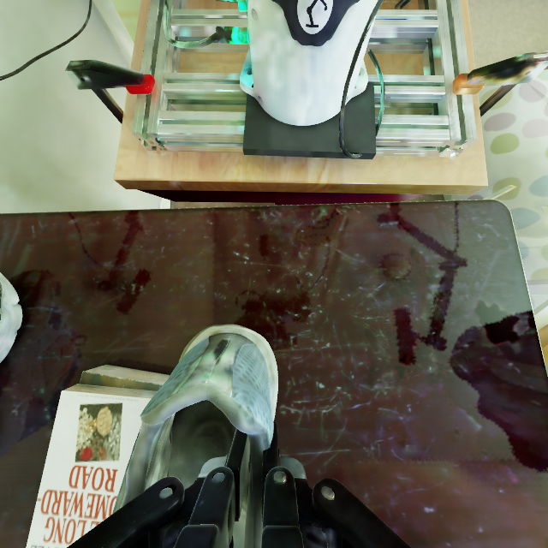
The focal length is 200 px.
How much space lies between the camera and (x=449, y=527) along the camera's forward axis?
0.778ft

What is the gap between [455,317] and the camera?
27.4 centimetres

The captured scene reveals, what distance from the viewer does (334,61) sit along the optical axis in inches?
8.91

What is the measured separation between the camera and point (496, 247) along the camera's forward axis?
0.947ft

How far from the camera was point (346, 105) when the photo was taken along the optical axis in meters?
0.292

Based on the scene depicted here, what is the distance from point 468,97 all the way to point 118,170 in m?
0.556

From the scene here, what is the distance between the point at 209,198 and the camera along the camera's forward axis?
406 mm

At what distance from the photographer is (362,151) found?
280mm

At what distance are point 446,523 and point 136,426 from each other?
0.379 metres

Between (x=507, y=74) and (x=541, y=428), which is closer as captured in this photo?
(x=541, y=428)

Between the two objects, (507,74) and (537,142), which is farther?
(537,142)

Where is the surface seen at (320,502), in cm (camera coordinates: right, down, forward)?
(1.7, 8.3, 7.2)

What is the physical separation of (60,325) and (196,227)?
23.1 cm

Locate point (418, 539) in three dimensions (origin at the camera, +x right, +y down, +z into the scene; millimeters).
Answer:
(171, 315, 236)

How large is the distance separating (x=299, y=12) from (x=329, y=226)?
8.39 inches

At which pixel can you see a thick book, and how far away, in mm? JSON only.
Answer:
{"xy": [110, 378], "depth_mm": 238}

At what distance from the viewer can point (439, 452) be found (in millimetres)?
249

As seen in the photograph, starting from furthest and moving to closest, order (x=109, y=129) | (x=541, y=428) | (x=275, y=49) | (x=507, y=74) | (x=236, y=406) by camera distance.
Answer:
(x=109, y=129) → (x=507, y=74) → (x=541, y=428) → (x=275, y=49) → (x=236, y=406)
